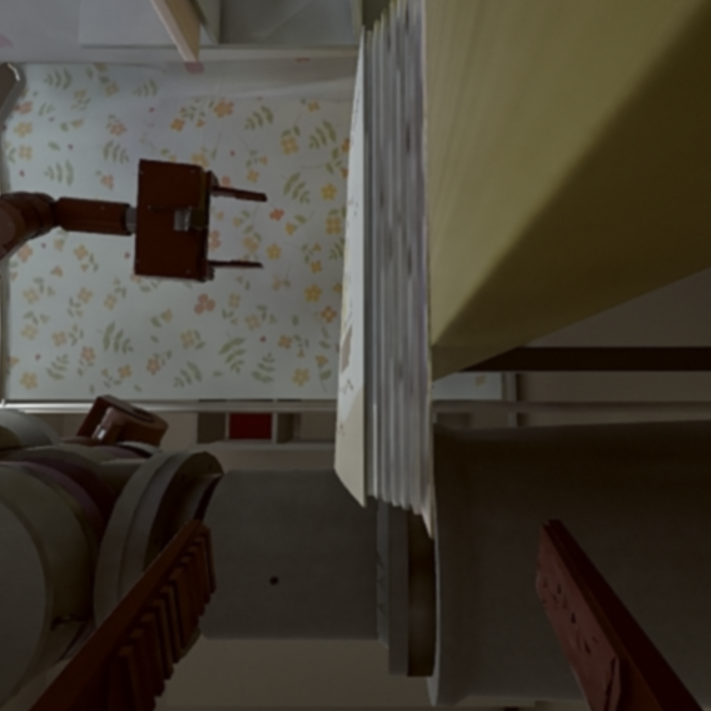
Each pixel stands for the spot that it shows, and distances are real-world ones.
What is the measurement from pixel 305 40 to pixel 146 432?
1.870 feet

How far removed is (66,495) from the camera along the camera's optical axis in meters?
0.26

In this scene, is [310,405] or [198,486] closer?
[198,486]

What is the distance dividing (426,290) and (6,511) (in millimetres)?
234

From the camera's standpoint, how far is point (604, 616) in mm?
87

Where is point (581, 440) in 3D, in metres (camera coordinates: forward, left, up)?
(0.248, -0.134, -0.050)

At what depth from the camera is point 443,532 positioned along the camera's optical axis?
0.21 metres

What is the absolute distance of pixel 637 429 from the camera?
0.840 feet

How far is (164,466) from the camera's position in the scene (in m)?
0.27

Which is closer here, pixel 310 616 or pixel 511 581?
pixel 511 581

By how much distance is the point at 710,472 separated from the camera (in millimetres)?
217

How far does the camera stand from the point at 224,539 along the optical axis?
0.805 ft

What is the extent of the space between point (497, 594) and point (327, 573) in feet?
0.29

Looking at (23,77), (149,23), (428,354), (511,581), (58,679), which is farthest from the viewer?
(23,77)

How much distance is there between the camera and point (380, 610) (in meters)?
0.23

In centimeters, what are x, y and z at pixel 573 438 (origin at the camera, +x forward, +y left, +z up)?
(25.1, -13.1, -5.0)

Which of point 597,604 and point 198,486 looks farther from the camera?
point 198,486

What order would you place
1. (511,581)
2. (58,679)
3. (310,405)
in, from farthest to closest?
(310,405), (511,581), (58,679)

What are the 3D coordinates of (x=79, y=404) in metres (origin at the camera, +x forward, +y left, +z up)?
(0.878, 0.523, -0.095)

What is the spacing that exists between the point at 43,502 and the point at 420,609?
0.20 m

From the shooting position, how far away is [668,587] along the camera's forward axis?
194 millimetres

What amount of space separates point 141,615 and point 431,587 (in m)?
0.15

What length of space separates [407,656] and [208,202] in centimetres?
63.3
